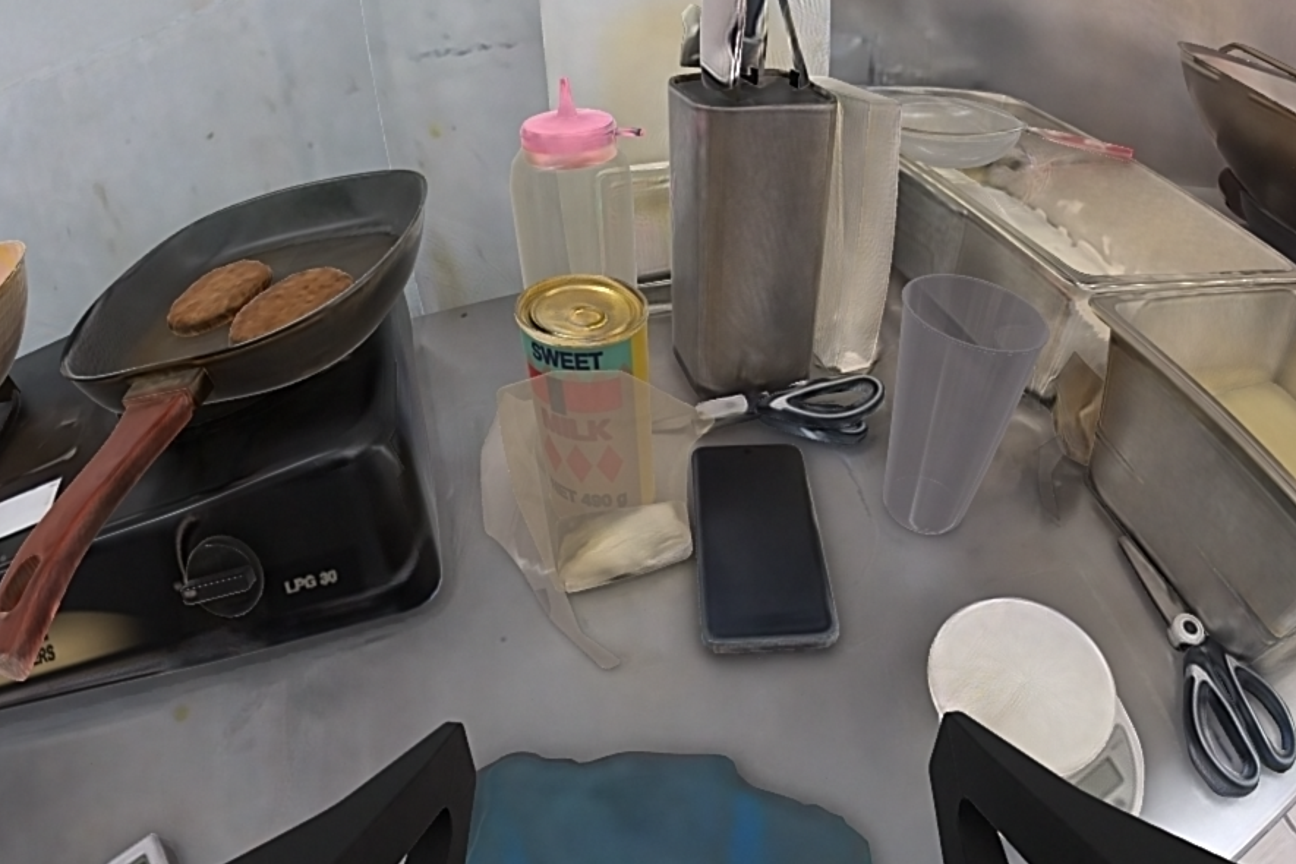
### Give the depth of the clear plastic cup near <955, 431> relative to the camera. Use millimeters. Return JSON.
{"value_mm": 377}

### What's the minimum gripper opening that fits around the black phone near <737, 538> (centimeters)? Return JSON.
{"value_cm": 8}

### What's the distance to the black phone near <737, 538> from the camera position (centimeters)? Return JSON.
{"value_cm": 43}

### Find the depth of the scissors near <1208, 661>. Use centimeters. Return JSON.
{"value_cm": 35}

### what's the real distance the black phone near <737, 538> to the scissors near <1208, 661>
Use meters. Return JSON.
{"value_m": 0.31}

